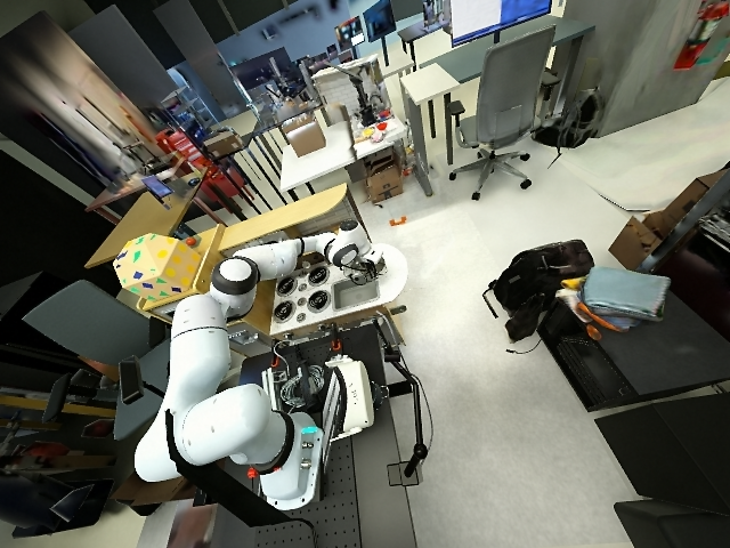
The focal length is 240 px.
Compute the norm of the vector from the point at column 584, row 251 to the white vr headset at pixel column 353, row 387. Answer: The distance of the point at column 584, row 251 from the white vr headset at pixel column 353, row 387 is about 1.286 meters.
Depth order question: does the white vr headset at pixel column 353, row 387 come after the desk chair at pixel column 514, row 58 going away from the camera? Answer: no
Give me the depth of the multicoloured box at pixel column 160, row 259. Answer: The image puts the multicoloured box at pixel column 160, row 259 at a depth of 0.873 meters.
